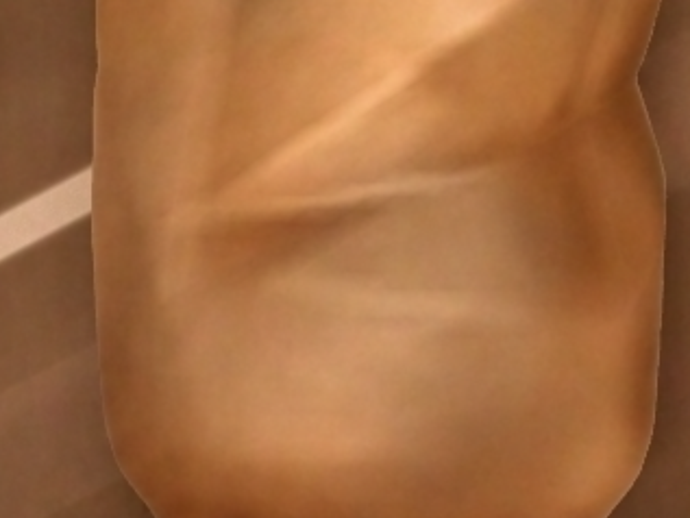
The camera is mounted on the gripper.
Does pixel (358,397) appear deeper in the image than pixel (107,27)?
no
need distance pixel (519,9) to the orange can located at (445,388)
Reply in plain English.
I get 0.039 metres.
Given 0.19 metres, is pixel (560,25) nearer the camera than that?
yes
